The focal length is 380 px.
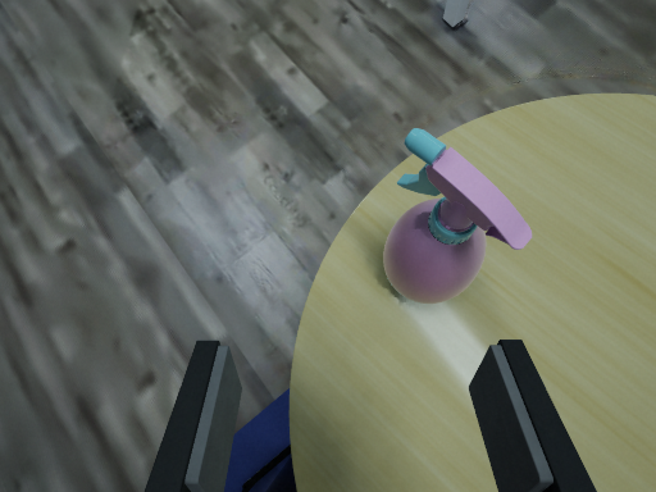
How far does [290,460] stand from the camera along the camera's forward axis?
2.802 ft

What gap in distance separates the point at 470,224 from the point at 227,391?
16.5 centimetres

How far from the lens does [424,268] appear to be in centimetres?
26.2

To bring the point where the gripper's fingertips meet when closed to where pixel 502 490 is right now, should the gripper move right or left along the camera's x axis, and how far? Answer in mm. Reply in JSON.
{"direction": "right", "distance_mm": 39}

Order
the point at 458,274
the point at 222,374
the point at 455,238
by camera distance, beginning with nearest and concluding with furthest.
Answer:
1. the point at 222,374
2. the point at 455,238
3. the point at 458,274

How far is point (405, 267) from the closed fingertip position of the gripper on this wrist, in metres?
0.166

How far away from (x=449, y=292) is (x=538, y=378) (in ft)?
0.626

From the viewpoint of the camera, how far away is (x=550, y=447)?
8.9 centimetres

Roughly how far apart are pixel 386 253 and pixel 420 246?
0.212 ft

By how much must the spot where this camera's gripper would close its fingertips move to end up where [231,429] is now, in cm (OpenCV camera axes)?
(-3.9, 1.7, -0.6)

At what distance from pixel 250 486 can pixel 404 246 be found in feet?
3.097

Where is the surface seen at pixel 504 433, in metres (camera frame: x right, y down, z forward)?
(0.048, 0.051, 0.103)

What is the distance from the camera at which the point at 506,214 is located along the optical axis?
0.185 meters

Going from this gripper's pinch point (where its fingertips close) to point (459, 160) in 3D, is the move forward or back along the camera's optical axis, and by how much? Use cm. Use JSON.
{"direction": "forward", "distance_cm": 6.2}

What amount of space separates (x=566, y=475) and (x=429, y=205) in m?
0.187

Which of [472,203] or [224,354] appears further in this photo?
[472,203]

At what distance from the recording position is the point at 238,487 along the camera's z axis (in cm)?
96.2

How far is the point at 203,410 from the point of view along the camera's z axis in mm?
97

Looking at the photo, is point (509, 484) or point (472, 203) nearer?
point (509, 484)

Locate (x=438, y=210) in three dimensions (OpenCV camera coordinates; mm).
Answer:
(66, -21, 223)

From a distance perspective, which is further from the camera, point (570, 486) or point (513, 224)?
point (513, 224)

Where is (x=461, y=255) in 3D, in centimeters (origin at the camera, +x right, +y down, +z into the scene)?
(8.7, 0.6, 24.5)

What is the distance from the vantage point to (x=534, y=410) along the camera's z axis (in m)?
0.096

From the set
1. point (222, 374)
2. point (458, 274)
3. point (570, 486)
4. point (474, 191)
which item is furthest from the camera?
point (458, 274)

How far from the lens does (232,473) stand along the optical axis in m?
0.972

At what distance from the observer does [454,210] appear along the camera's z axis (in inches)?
7.95

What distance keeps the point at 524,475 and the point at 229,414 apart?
81 mm
